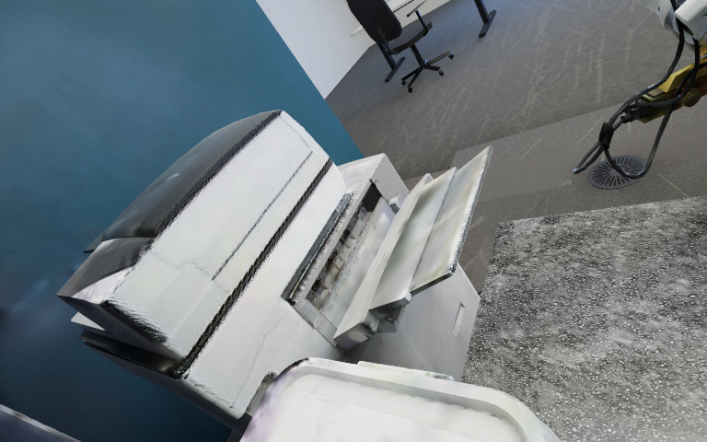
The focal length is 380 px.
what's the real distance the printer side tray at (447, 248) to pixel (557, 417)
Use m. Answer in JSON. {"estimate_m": 0.248}
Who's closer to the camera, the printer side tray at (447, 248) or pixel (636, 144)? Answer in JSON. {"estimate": "printer side tray at (447, 248)"}
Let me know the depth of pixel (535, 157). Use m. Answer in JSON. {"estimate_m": 2.090}
